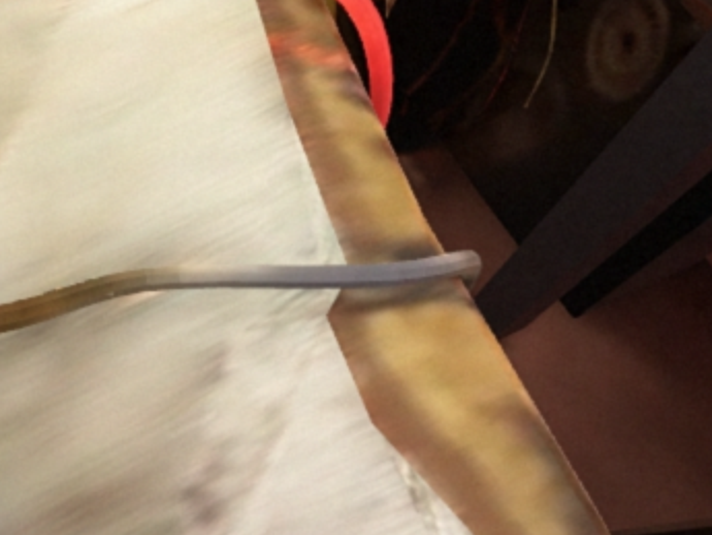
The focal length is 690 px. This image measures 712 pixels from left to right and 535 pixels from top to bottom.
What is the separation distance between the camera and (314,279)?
79mm

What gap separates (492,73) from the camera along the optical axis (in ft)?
3.200

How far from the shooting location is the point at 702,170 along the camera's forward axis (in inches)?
26.32

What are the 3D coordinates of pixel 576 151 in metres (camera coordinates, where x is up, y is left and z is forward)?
(0.118, -0.217, 0.907)

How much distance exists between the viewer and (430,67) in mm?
1081

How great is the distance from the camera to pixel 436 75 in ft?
3.530

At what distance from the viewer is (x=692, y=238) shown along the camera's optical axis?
0.871 m

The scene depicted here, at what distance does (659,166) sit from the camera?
0.645 m

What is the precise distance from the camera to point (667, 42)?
759mm

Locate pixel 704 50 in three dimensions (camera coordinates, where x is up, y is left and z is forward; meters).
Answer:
(0.137, -0.210, 0.577)

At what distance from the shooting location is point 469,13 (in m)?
0.967
